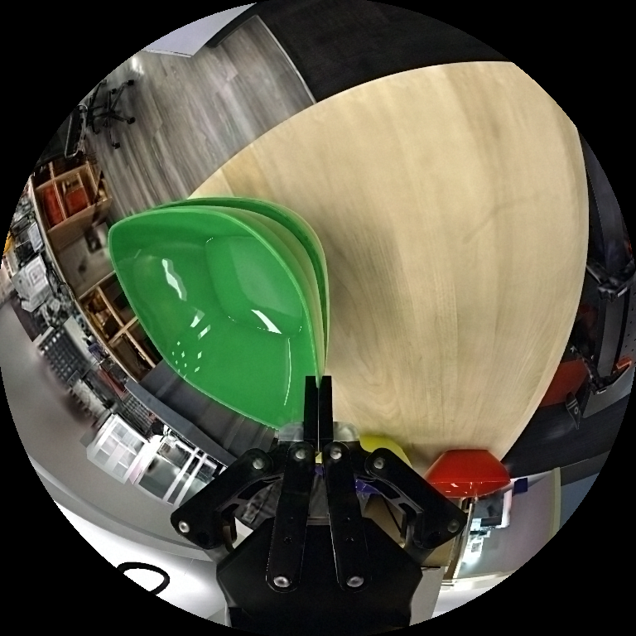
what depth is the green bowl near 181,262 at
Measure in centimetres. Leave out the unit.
18.4
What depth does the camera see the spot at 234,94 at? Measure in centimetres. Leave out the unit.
68.3
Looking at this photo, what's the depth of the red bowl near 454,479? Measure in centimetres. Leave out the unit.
26.5
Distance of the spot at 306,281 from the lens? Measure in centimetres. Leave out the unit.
8.1
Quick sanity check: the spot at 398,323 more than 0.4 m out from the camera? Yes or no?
no
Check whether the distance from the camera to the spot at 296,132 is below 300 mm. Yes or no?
yes
